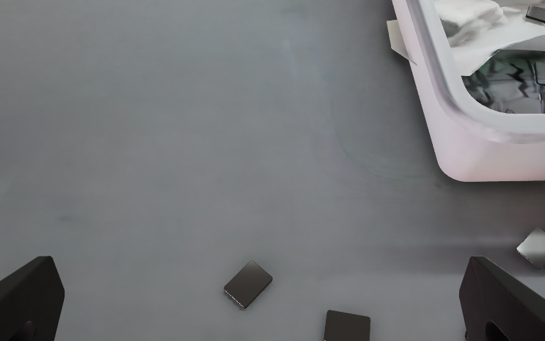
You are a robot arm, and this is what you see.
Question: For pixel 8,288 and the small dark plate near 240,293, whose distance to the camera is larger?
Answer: the small dark plate near 240,293

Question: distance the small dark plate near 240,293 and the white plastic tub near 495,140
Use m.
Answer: 0.123 m

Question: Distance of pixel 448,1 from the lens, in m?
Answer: 0.294 m

